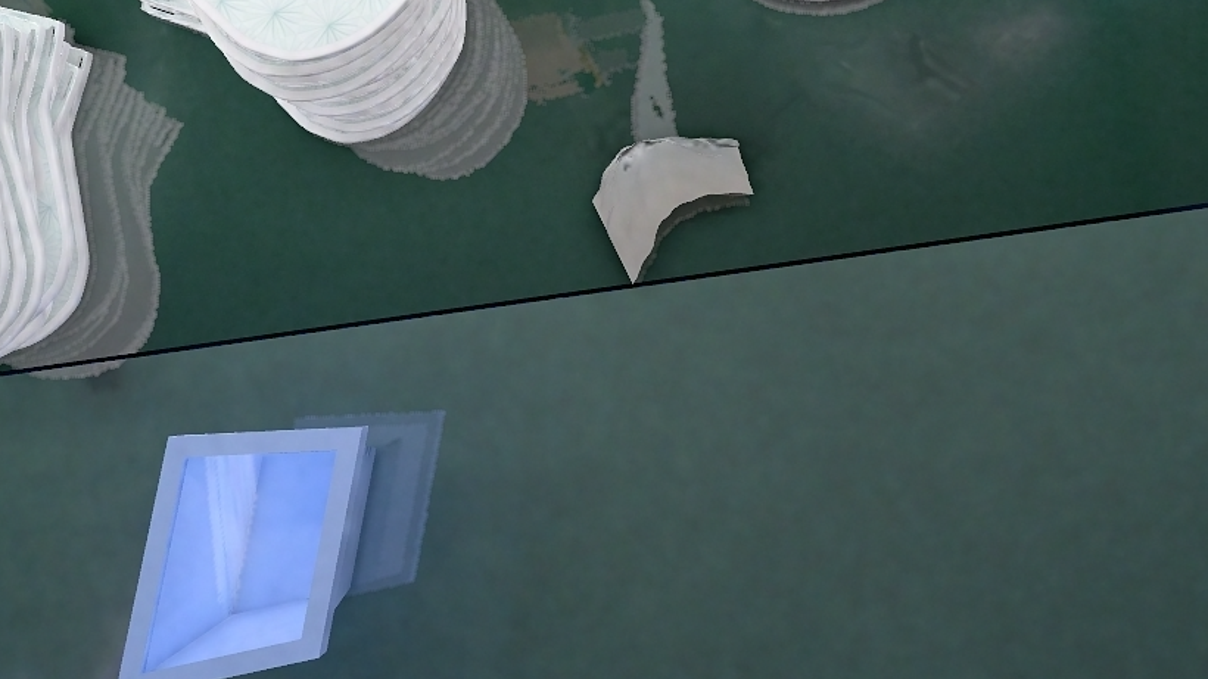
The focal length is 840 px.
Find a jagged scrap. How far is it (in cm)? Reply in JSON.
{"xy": [656, 177], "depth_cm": 61.8}
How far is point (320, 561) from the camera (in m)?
0.547
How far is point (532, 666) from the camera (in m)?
0.630
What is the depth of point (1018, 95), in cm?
64.1
